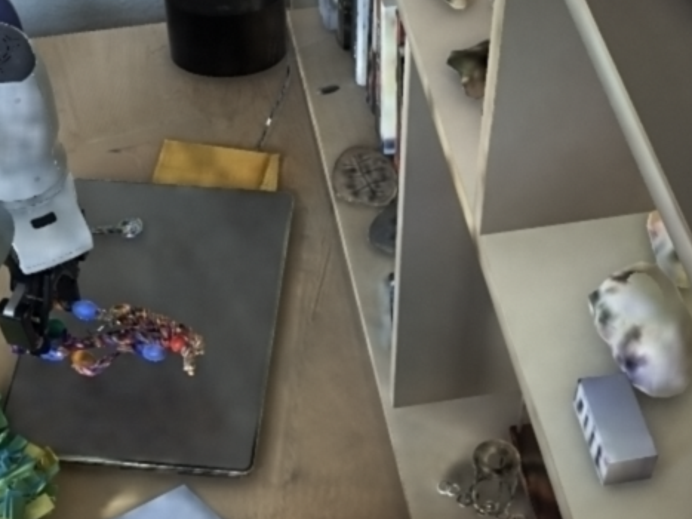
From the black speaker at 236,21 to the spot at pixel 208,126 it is 0.12 metres.
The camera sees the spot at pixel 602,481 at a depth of 0.79 metres.
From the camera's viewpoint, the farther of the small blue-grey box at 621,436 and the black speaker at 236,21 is the black speaker.
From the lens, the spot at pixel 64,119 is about 1.67 metres away.
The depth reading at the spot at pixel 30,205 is 1.21 metres.
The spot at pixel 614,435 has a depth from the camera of 0.79 metres.
